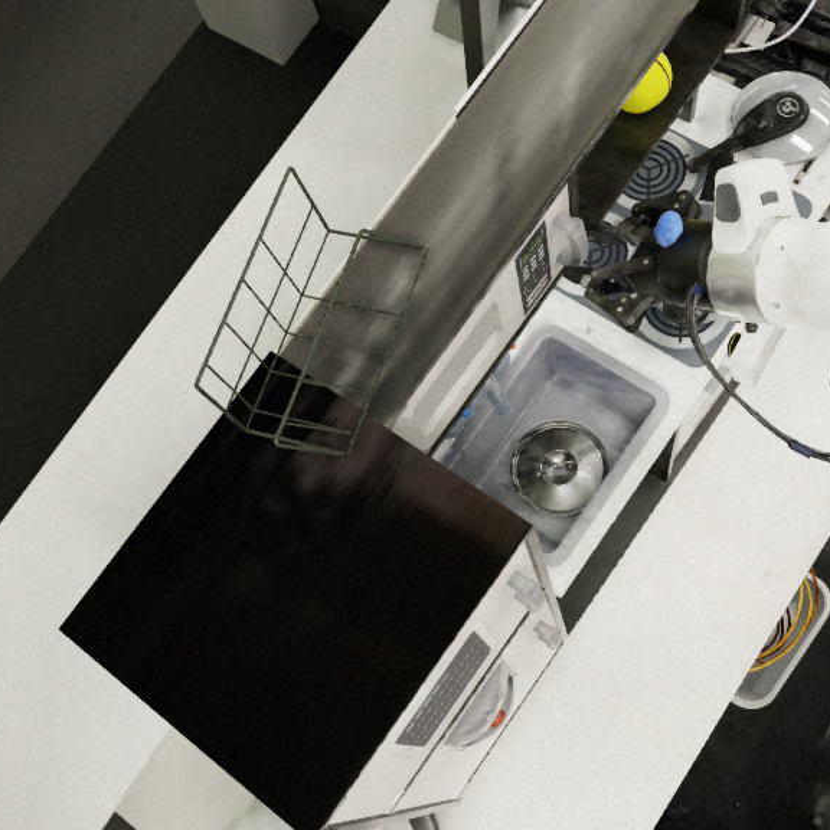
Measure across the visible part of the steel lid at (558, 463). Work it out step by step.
Physical size ~ 11.9 cm
Opposite edges: (530, 505), (584, 426)
Apparent size = sqrt((584 - 530)**2 + (505 - 426)**2) = 96 px
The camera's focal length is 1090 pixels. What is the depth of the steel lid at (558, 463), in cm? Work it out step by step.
Depth = focal length * physical size / apparent size = 1090 * 11.9 / 96 = 135.1 cm
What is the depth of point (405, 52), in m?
1.535
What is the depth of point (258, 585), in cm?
90.9
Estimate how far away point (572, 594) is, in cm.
165.6
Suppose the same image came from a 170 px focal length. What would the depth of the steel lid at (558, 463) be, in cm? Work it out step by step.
Depth = focal length * physical size / apparent size = 170 * 11.9 / 96 = 21.1 cm
